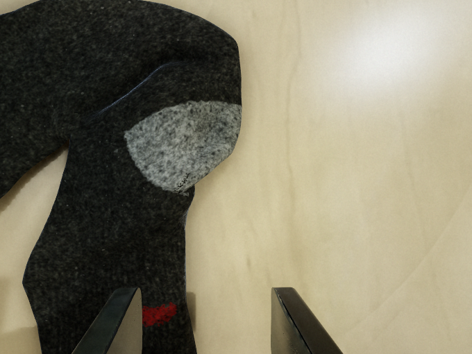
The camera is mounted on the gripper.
[request] Point column 144, row 10, left or right of the fingertips, and how much?
[reply] 3 centimetres to the left
[request] Point column 179, row 28, left or right of the fingertips, and how much?
[reply] 1 centimetre to the left
[request] Point column 148, row 179, left or right of the fingertips, and how much?
[reply] 2 centimetres to the left
[request] remaining gripper advance to point column 179, row 28?
[reply] Around 3 centimetres
